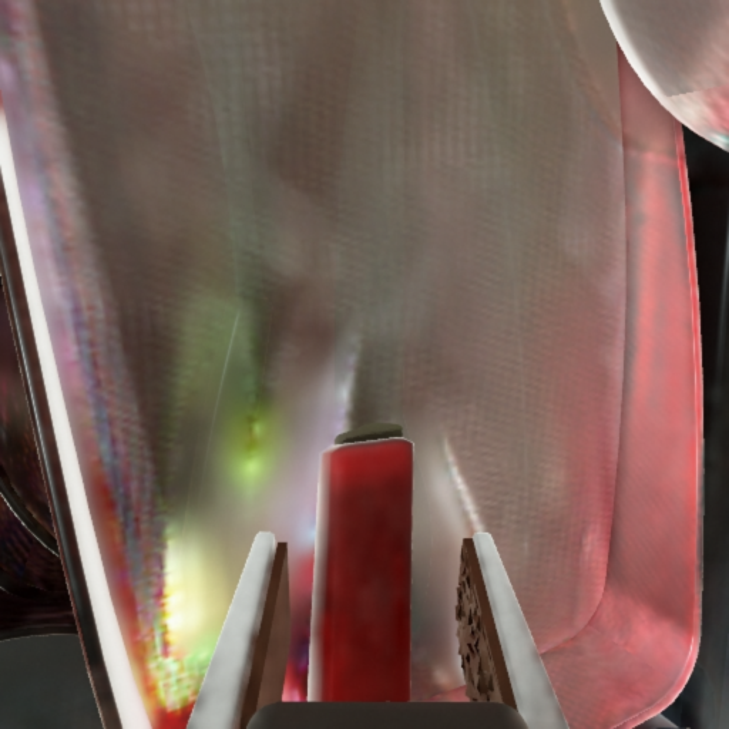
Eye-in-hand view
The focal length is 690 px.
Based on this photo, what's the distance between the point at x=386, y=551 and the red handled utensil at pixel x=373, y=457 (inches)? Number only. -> 0.8
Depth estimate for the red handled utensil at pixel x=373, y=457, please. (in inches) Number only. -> 5.9
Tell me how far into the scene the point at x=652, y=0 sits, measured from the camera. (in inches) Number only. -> 4.8
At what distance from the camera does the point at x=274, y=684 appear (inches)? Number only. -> 4.9
